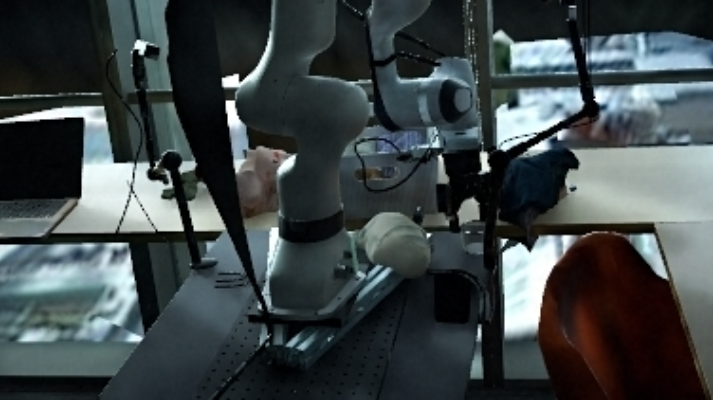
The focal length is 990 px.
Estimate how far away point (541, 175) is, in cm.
214.0
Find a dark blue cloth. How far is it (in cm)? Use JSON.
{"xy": [530, 192], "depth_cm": 210.8}
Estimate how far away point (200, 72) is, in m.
1.732
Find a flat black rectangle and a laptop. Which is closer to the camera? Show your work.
Flat black rectangle: pixel (448, 308), depth ≈ 179.2 cm
Laptop: pixel (31, 158), depth ≈ 252.6 cm
Comparison: 179.2 < 252.6
Closer: flat black rectangle
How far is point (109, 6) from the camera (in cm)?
265.6
